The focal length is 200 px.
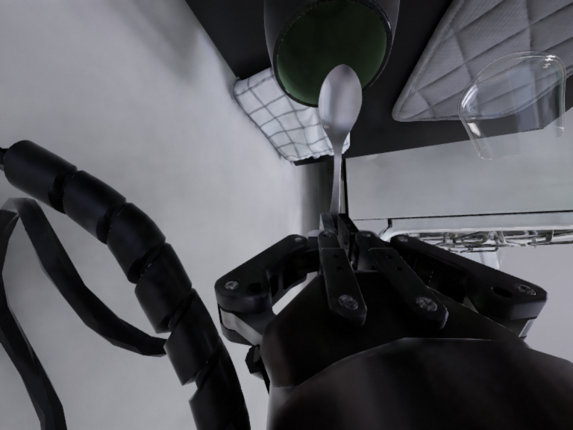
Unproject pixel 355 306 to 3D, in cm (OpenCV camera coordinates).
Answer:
(2.2, 3.0, 6.7)

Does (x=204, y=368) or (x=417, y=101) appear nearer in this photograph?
(x=204, y=368)

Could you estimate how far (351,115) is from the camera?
164mm

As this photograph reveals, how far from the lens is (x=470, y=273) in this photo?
87mm

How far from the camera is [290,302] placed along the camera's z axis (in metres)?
0.078

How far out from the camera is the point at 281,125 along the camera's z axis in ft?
1.220

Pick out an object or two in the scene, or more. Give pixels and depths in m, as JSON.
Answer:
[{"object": "clear stemless glass", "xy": [526, 119], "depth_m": 0.215}, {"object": "metal spoon", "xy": [339, 81], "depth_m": 0.159}]

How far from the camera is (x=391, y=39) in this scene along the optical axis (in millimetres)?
139

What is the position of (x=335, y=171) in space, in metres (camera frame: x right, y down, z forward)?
(0.038, -0.034, 0.160)

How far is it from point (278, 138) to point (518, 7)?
0.324 m

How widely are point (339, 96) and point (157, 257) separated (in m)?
0.171

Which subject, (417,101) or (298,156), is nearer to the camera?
(417,101)

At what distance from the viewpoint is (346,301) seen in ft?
0.225

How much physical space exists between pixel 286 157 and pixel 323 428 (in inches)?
18.14

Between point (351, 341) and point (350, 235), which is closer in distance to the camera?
point (351, 341)

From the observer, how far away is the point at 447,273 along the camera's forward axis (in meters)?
0.096

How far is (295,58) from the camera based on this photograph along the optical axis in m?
0.212

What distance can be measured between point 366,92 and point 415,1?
114mm
